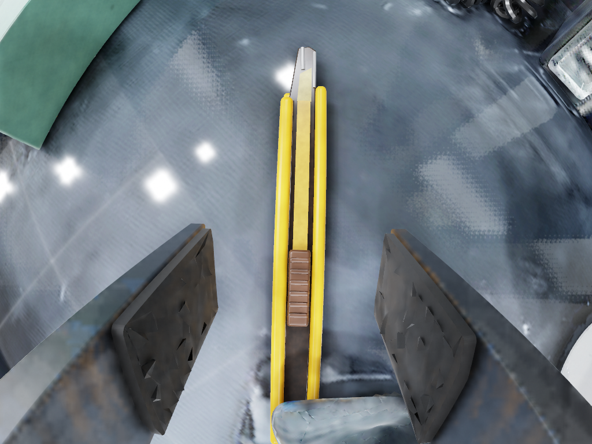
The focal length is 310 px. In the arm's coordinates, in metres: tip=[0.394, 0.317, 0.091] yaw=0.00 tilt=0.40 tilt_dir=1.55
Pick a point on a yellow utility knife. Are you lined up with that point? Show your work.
Yellow utility knife: pixel (307, 170)
Going straight down, the gripper lands at: (296, 271)
Offset right in the image ≈ 0.002 m
Offset up in the image ≈ 0.032 m
Image right, in the arm's axes = (cos(yaw), sin(yaw)) = (cos(0.00), sin(0.00)) = (1.000, 0.000)
Image up, in the arm's axes = (-sin(yaw), cos(yaw)) = (0.000, 1.000)
Move = offset right × image right + offset up × image up = 0.002 × (1.000, 0.000) + 0.032 × (0.000, 1.000) = (0.002, 0.032) m
New position = tip + move = (0.394, 0.317) + (0.002, 0.032) = (0.396, 0.349) m
Distance to move = √(0.002² + 0.032²) = 0.032 m
Lined up (within 0.02 m)? 0.032 ≥ 0.02, so no
